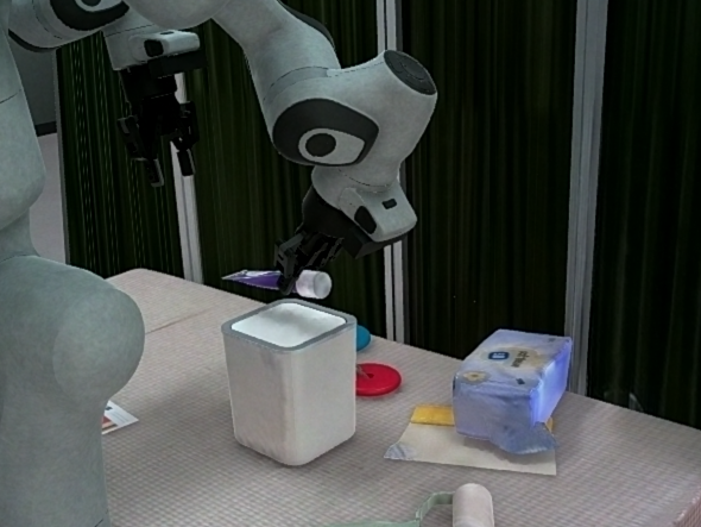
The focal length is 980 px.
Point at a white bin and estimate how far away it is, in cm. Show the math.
Pixel: (300, 412)
Endpoints: (288, 298), (288, 464)
Apparent size = 464 − 298 = 166 px
Real size ≈ 22.5 cm
Depth = focal length × real size / apparent size = 980 × 22.5 / 166 = 132.8 cm
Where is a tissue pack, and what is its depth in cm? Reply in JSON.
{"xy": [491, 395], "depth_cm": 125.1}
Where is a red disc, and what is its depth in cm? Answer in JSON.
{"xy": [392, 378], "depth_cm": 144.0}
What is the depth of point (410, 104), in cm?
101.2
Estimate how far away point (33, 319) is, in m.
0.749
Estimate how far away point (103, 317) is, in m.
0.752
